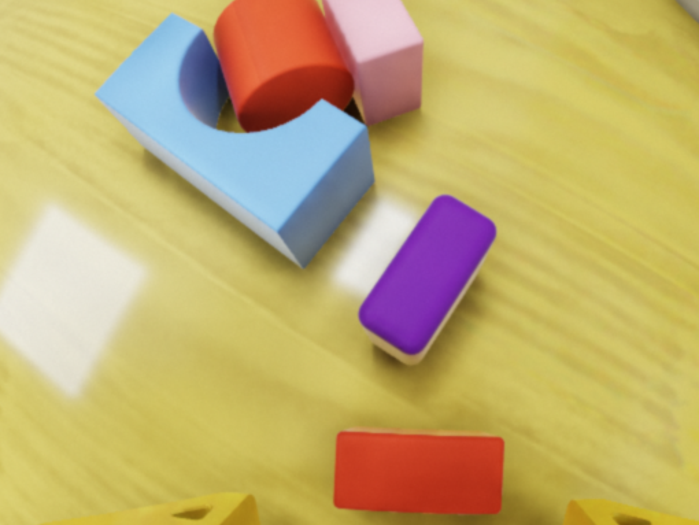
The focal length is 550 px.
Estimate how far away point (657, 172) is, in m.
0.131
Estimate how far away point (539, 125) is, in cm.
13.4
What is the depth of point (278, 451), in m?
0.119
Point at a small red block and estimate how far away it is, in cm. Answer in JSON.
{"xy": [417, 484], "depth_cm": 8.9}
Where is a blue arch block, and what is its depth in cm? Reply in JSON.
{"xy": [310, 181], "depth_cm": 10.2}
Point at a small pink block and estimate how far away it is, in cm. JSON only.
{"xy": [370, 0], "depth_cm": 11.1}
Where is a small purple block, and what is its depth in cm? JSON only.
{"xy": [422, 267], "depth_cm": 9.7}
